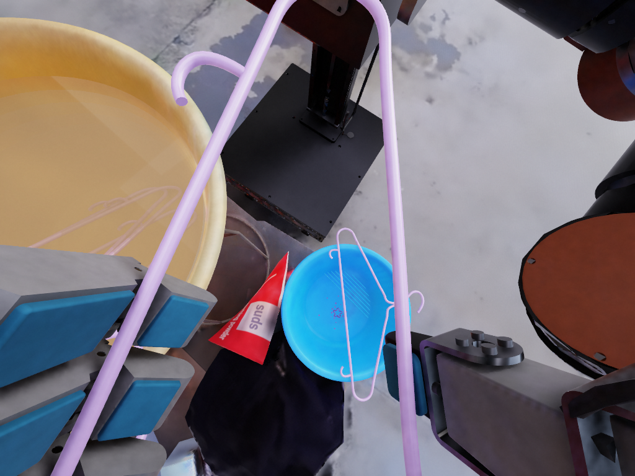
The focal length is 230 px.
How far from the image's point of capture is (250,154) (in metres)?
0.87

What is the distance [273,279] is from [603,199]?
2.049ft

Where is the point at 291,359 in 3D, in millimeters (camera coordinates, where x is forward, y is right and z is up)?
(668, -77, -356)

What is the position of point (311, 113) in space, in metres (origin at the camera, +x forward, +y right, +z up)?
(0.879, -0.023, 0.483)

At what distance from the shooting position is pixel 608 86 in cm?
25.9

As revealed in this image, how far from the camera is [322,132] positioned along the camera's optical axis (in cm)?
90.2

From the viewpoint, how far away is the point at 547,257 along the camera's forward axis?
142mm

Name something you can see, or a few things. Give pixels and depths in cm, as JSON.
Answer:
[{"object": "light purple hanger", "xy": [136, 307], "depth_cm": 7.8}]

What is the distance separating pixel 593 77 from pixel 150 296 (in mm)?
476

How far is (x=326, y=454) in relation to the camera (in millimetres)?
649

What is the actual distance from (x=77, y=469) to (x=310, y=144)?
94.1 centimetres

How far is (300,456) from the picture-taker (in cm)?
61.7

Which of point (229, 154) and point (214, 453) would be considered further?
point (229, 154)

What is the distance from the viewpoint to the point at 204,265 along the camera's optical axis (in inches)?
7.66

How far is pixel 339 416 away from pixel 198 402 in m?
0.41

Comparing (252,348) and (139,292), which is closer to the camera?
(139,292)

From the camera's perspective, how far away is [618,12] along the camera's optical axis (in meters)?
0.20

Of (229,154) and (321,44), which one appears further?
(229,154)
